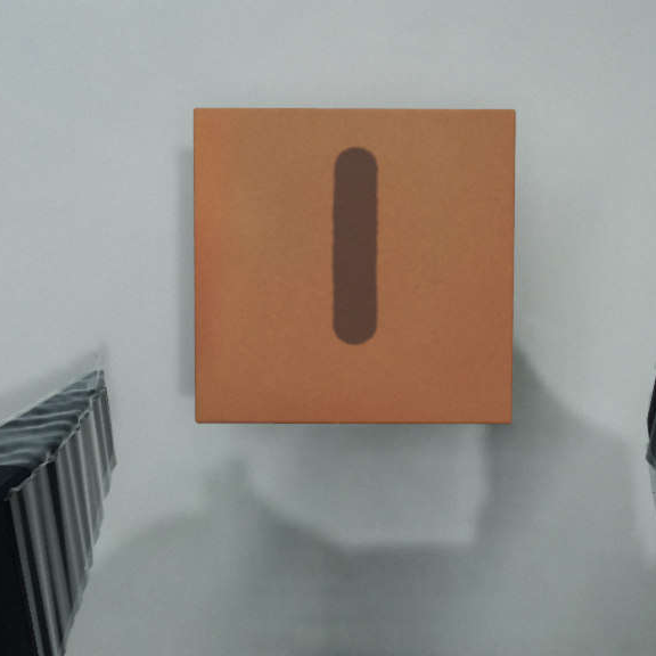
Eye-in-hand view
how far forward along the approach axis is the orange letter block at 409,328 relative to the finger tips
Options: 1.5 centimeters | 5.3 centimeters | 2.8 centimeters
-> 1.5 centimeters
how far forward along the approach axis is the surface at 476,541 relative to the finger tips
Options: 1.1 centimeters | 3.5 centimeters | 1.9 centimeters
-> 3.5 centimeters
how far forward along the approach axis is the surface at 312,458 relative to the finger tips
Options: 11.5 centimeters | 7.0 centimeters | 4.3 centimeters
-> 4.3 centimeters
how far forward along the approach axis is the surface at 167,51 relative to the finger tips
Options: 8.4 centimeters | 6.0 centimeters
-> 8.4 centimeters
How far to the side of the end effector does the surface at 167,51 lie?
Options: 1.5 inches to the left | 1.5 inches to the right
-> 1.5 inches to the left
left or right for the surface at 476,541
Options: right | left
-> right
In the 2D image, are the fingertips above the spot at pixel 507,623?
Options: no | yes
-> yes
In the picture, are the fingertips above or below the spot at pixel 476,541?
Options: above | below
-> above
